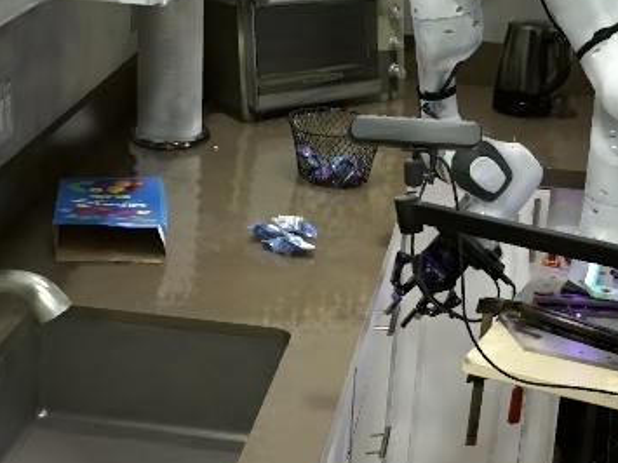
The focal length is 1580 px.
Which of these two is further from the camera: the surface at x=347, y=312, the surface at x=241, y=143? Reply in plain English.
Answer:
The surface at x=241, y=143 is the farther one.
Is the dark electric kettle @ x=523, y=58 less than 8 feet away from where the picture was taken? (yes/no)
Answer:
no
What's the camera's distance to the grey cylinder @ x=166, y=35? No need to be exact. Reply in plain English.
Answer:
The camera is 10 feet from the grey cylinder @ x=166, y=35.
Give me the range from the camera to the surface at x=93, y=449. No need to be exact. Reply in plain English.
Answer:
I'd estimate 7 feet.
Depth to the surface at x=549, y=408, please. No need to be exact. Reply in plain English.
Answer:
Approximately 11 feet.
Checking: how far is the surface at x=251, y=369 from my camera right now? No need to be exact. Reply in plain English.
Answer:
Its depth is about 8 feet.
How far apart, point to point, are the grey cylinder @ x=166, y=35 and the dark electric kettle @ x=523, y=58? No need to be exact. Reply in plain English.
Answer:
Close to 3 feet.
